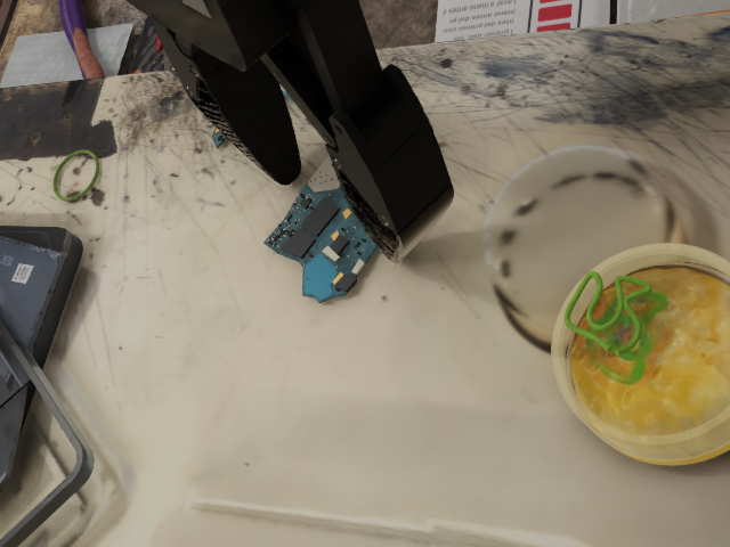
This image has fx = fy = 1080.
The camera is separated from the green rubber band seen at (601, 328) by 337mm.
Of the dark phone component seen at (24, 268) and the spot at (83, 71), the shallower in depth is the dark phone component seen at (24, 268).
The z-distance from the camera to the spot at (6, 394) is 465mm.
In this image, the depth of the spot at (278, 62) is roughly 333mm.
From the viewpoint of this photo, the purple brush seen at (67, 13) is 683mm away.
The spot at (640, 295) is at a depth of 339mm.
